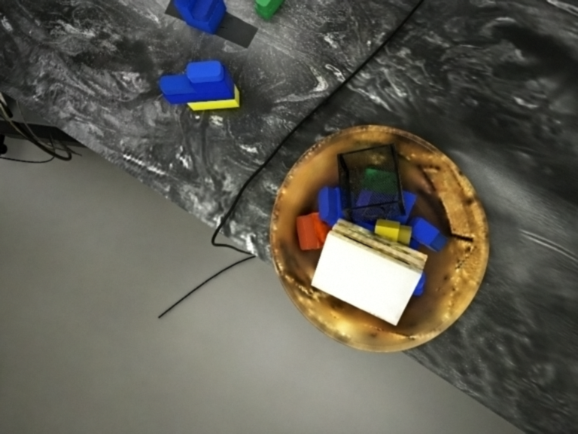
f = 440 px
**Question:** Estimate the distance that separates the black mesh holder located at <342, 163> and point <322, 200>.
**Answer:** About 3.0 in apart.

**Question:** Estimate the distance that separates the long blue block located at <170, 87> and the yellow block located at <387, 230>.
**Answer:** About 18.1 in apart.

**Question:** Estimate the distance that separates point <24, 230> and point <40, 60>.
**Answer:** About 49.7 in apart.

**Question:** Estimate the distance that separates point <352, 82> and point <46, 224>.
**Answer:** About 64.8 in apart.

